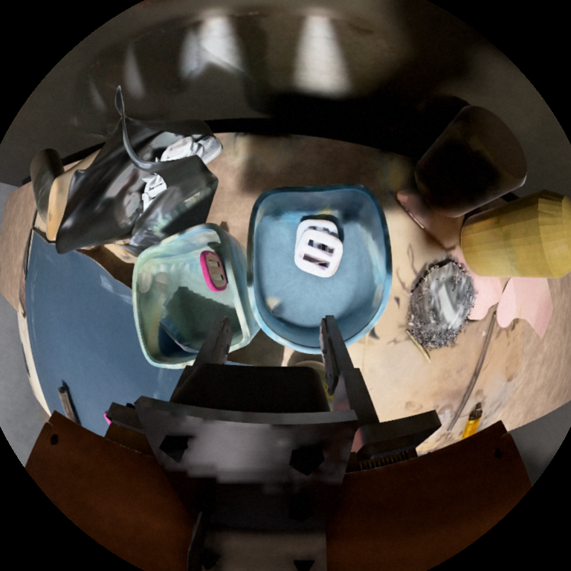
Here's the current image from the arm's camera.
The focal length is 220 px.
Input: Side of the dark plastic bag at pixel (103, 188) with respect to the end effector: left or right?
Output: Left, I think.
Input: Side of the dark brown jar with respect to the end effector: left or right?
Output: Right, I think.
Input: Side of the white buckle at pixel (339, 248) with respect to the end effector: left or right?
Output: Right, I think.
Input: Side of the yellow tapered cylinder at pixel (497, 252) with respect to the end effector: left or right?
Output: Right, I think.
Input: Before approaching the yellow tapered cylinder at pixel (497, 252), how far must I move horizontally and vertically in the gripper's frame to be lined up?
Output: It's 199 millimeters right and 38 millimeters up.
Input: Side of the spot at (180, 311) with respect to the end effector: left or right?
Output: Left, I think.
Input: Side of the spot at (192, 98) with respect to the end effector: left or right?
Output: Left, I think.
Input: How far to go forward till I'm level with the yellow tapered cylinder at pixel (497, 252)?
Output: Looks like 40 millimeters.
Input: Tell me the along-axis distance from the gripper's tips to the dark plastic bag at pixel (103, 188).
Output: That'd be 89 millimeters.
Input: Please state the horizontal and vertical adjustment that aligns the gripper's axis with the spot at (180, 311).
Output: Shift 106 millimeters left and 52 millimeters down.
